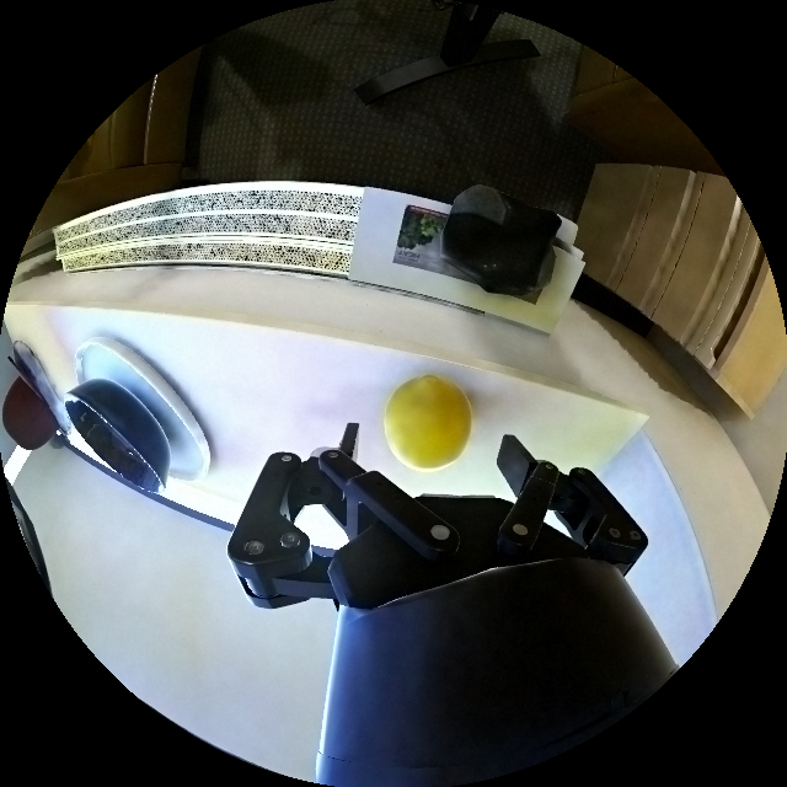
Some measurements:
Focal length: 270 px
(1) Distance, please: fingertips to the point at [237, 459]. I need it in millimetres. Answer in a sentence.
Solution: The Euclidean distance from the gripper fingertips to the point at [237, 459] is 273 millimetres.
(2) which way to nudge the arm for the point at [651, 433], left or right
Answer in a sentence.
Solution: To bring the tool in line with the point at [651, 433], nudge it right.
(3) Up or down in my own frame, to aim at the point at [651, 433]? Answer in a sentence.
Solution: Judging by the wrist camera, the tool tip reaches alignment with the point at [651, 433] by moving down.
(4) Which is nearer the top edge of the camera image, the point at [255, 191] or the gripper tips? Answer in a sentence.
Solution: The point at [255, 191] is nearer the top of the camera image than the gripper tips.
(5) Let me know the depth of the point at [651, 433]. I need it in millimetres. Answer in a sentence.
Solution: The point at [651, 433] has a depth from the camera of 243 millimetres.
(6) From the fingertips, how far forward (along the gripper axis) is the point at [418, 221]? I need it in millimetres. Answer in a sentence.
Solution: Along the gripper's pointing direction, the point at [418, 221] lies ahead of the fingertips by 166 millimetres.
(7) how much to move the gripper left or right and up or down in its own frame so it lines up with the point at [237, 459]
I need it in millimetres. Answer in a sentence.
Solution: Aligning the claw with the point at [237, 459] in the gripper's own frame takes 228 millimetres to the left and 99 millimetres down.
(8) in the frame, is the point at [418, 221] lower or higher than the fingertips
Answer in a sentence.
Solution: In the frame, the point at [418, 221] appears higher than the fingertips.
